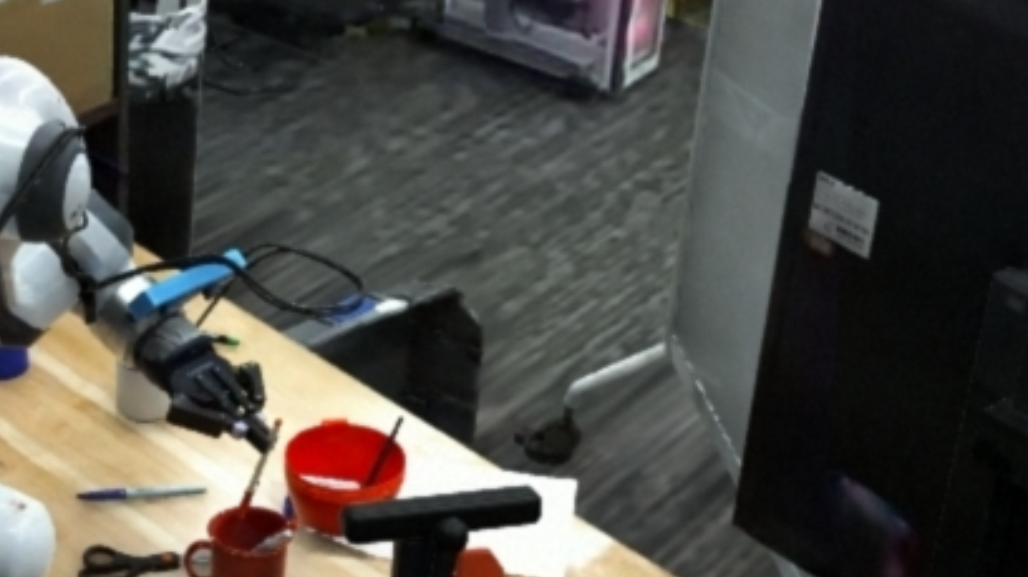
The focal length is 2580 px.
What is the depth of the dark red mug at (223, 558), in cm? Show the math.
True size ≈ 10.7 cm
Endpoints: (184, 558), (286, 558)
Size in pixels = 286 - 184 = 102 px
Depth = focal length · true size / size in pixels = 2580 · 10.7 / 102 = 270.6 cm
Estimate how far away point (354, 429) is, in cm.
293.9
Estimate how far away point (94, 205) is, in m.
2.610
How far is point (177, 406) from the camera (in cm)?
262.3
